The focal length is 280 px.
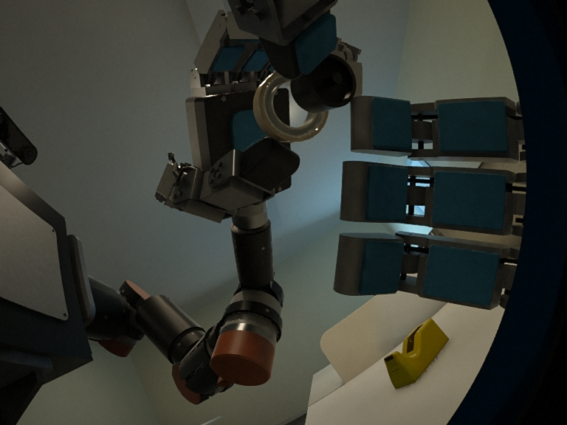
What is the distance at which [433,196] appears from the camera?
10.9cm

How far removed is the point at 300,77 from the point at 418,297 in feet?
3.34

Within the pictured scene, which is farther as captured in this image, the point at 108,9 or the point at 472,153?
the point at 108,9

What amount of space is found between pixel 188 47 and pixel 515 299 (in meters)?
2.03

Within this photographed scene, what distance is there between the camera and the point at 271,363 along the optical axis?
0.28 meters

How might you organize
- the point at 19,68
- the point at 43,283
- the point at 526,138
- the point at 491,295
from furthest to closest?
the point at 19,68, the point at 43,283, the point at 491,295, the point at 526,138

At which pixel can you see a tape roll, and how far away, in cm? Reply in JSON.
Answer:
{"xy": [264, 111], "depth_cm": 13.7}

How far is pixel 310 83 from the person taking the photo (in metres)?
0.11

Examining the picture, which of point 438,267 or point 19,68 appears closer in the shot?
point 438,267

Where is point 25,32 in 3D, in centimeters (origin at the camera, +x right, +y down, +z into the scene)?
(-141.6, -99.1, 86.0)

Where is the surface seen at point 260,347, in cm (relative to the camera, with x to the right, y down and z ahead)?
(-2.4, 14.2, 27.5)

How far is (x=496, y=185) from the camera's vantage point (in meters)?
0.09

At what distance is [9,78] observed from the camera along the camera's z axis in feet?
3.17

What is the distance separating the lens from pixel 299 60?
0.300 feet

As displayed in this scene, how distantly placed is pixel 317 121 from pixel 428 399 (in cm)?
38.1

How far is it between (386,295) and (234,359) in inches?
32.35

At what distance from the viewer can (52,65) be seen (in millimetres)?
1117

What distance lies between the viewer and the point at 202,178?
18.9 centimetres

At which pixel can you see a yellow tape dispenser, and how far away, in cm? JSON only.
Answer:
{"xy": [424, 348], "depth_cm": 44.6}
